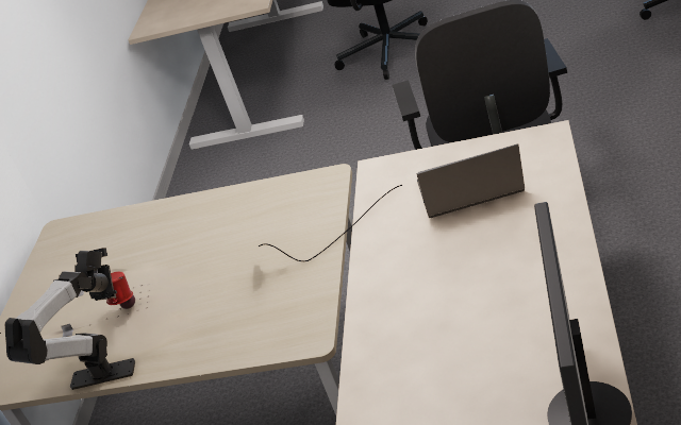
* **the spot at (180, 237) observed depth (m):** 3.5
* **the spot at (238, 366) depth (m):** 2.9
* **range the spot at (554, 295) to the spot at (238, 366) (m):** 1.1
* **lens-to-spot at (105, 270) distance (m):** 3.0
